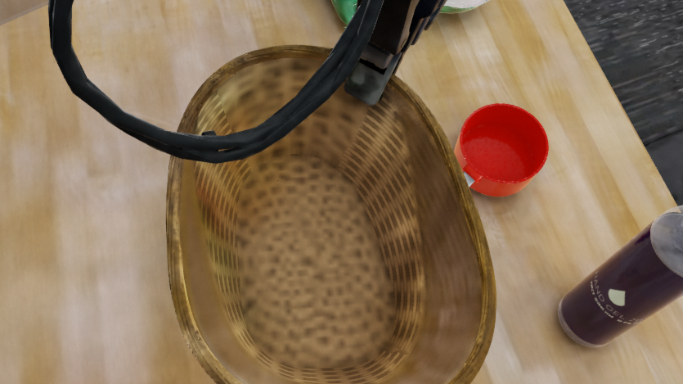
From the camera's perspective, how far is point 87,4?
2.040 ft

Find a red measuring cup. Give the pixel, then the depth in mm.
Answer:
(490, 158), 611 mm

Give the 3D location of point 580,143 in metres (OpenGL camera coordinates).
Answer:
(0.220, 0.045, -0.655)

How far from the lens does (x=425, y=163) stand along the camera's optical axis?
16.18 inches

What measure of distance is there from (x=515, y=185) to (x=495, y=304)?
22.7cm

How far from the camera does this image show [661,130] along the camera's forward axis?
2.045 m

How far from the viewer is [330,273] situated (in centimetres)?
41.7

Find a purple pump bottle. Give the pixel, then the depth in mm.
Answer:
(614, 286), 484 mm

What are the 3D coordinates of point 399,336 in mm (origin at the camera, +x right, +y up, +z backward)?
(33, -82, -406)

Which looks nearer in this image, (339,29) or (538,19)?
(339,29)

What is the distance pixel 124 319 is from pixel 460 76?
0.375 m

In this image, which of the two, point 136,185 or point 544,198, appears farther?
point 544,198

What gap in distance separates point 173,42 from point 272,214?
0.264 metres

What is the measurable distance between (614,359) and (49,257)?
42.8 cm

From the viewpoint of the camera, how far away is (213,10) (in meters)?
0.648

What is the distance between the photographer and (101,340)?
476mm

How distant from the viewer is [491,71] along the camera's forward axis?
26.74 inches

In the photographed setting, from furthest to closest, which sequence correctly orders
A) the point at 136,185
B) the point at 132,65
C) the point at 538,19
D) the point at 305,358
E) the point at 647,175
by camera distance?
the point at 538,19 > the point at 647,175 > the point at 132,65 > the point at 136,185 > the point at 305,358

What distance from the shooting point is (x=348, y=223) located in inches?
17.12
